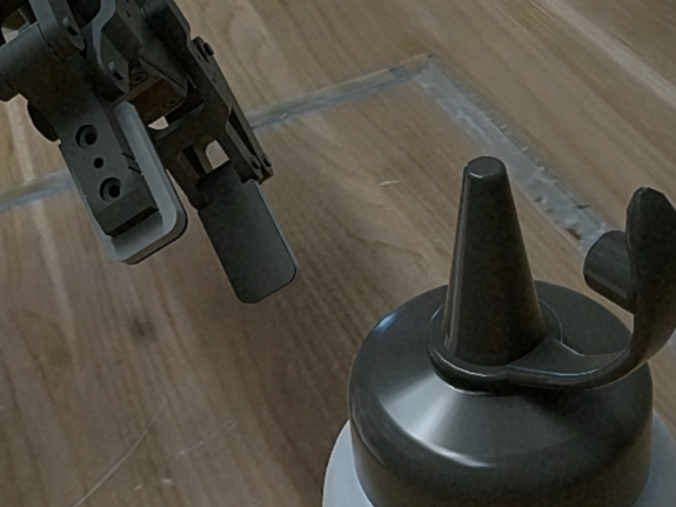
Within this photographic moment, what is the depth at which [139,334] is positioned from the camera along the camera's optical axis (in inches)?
20.50

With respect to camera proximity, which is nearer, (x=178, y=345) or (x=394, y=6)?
(x=178, y=345)

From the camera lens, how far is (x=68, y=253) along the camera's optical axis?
0.579 metres

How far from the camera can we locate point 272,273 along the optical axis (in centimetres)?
35.8

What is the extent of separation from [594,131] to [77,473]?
0.325 meters

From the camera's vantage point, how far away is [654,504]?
0.548 feet

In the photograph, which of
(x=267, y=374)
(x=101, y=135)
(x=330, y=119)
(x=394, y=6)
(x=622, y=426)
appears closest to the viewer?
(x=622, y=426)

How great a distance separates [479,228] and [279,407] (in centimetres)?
33.6

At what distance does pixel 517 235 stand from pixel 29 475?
1.180 feet

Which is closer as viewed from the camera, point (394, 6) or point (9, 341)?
point (9, 341)

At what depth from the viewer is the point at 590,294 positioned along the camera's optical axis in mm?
502

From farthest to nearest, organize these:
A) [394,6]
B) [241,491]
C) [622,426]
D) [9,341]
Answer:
[394,6]
[9,341]
[241,491]
[622,426]

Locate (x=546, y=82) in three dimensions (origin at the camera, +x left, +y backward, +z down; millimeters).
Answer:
(-118, -645, -96)

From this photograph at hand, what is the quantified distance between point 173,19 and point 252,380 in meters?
0.189

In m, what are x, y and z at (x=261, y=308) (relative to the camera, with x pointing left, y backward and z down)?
(0.036, -0.524, 0.026)

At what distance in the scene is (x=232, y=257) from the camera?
1.193ft

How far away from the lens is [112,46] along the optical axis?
0.972 feet

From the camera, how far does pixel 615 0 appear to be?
0.708 metres

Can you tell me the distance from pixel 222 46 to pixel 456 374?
1.987ft

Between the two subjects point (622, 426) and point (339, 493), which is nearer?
point (622, 426)

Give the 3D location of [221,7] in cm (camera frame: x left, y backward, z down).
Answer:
(8.2, -78.0, -17.1)

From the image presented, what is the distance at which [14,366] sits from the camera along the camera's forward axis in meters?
0.515

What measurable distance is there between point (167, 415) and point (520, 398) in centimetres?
33.9
